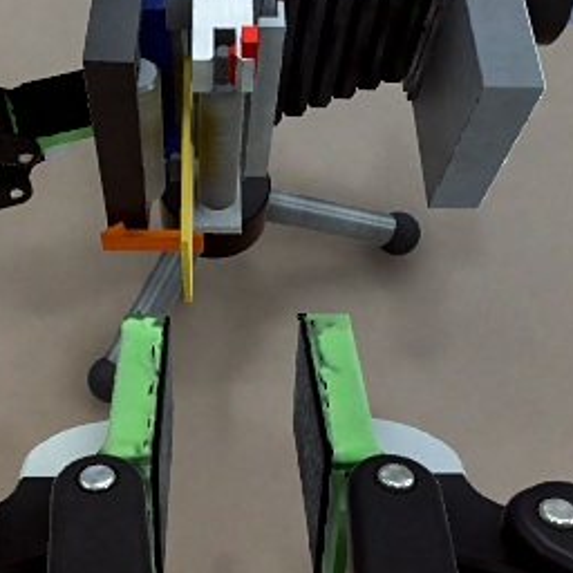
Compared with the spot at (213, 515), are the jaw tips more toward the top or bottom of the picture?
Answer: Top.
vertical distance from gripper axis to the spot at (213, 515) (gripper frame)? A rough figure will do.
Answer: Down: 16 cm.
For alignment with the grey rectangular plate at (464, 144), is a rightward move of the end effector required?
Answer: Yes.
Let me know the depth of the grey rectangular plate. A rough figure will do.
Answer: 23 cm.
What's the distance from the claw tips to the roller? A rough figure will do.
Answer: 10 cm.
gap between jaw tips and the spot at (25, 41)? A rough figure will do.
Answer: 36 cm.
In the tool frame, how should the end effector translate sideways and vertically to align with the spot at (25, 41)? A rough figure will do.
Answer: Left: 10 cm / down: 2 cm.
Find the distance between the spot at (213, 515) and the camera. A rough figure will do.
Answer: 34 cm.
